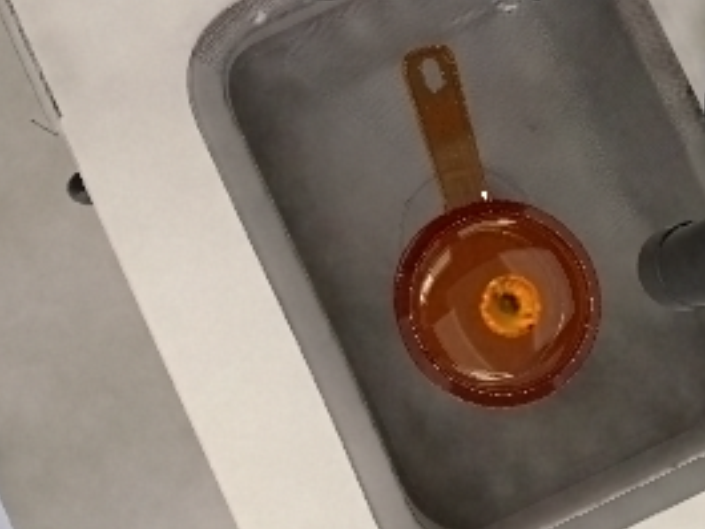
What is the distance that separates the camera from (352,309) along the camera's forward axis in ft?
1.72

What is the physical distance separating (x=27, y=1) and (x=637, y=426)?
31.3cm

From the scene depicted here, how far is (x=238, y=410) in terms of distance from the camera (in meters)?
0.45

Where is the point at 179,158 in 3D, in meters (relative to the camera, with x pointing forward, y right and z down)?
(0.454, -0.067, -0.041)

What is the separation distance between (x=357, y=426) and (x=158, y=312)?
0.284ft

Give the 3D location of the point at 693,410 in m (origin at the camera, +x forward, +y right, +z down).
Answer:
(0.530, 0.145, 0.062)

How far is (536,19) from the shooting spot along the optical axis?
1.742 ft

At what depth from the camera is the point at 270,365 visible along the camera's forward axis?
0.46 metres

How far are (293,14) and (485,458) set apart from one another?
209 millimetres

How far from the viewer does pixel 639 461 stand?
0.51m

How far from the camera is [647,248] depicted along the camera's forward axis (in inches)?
14.25

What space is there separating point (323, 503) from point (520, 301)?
0.368 feet

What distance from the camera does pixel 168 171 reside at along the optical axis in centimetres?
45.3

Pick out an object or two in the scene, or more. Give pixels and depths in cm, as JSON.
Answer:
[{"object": "round translucent amber cookware", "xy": [493, 304], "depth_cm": 48.3}, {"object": "translucent amber pot", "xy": [456, 184], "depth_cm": 50.3}]

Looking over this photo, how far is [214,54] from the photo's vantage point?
1.480 ft
